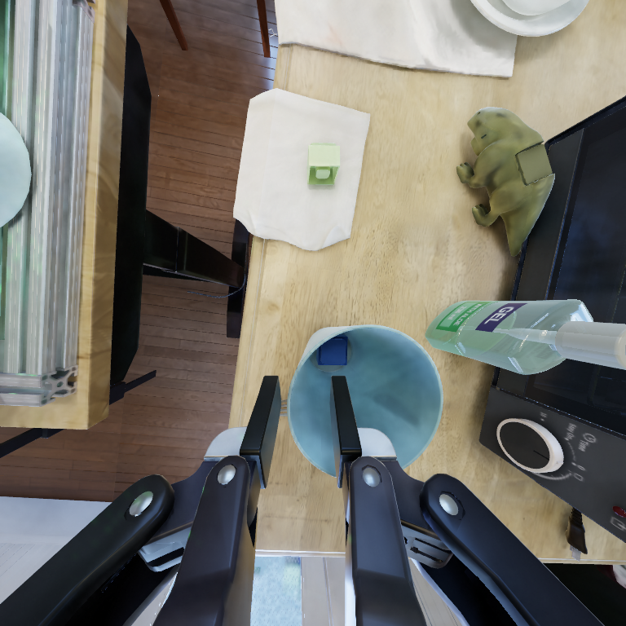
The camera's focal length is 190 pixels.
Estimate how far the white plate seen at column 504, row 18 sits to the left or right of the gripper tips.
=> Right: 21.4 centimeters
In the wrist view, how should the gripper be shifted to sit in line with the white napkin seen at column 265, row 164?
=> Left: 4.8 centimeters / up: 14.3 centimeters
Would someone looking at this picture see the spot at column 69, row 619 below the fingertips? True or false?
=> True
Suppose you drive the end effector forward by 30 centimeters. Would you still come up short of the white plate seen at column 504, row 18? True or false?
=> False
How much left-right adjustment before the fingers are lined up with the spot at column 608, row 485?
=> Right: 22.8 centimeters
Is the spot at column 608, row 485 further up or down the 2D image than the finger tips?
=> Down
